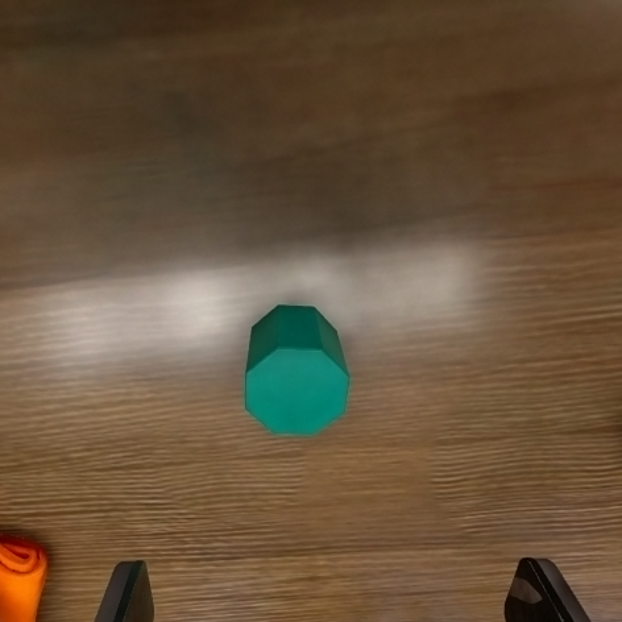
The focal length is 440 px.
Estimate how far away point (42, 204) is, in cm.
16.7
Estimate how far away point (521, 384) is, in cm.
20.5
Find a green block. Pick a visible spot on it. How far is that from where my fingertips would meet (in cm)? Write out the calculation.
Where the fingertips would meet: at (325, 544), depth ~ 11.7 cm
Green block: at (314, 382), depth ~ 15.7 cm
Forward = object depth - fingertip depth = 15.7 - 11.7 = 4.0 cm
Right of the fingertips ~ 0.0 cm
Down from the fingertips ~ -4.1 cm
Total distance = sqrt(forward**2 + right**2 + down**2) = sqrt(4.0**2 + 0.0**2 + (-4.1)**2) = 5.7 cm
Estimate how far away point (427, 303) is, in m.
0.186
